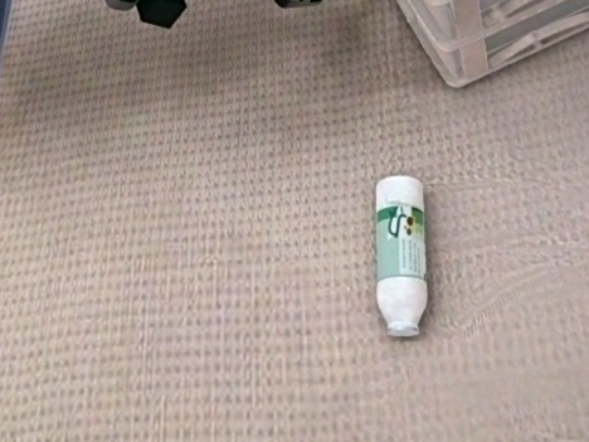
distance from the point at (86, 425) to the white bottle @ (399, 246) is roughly 27.8cm
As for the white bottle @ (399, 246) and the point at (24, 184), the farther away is the point at (24, 184).
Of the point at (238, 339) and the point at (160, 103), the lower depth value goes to the point at (238, 339).
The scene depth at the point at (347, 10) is 67.8cm.
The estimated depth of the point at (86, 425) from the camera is 62.2cm.
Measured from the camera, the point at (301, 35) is 68.4cm away.
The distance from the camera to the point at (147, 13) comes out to 55.4cm.
